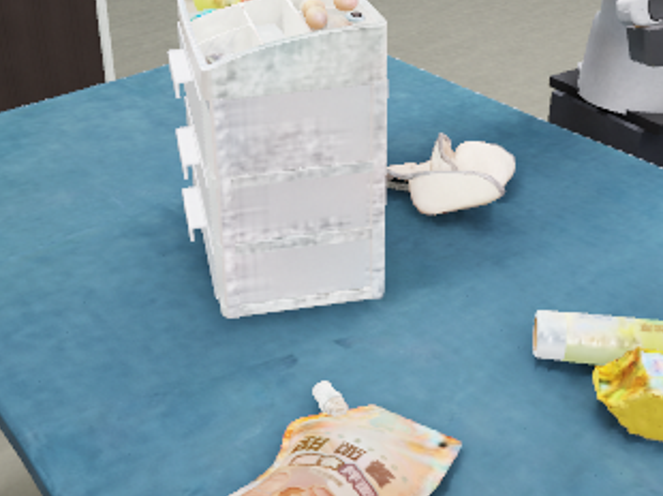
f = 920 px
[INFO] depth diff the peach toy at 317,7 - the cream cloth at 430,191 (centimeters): -22.2
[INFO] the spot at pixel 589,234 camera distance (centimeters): 88.5
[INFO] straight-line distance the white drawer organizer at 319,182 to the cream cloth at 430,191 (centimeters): 20.3
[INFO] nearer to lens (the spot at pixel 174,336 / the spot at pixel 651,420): spot at pixel 651,420
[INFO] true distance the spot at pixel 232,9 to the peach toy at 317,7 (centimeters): 10.4
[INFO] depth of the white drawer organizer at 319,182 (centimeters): 72.2
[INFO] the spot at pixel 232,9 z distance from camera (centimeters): 74.6
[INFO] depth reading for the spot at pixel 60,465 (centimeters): 63.3
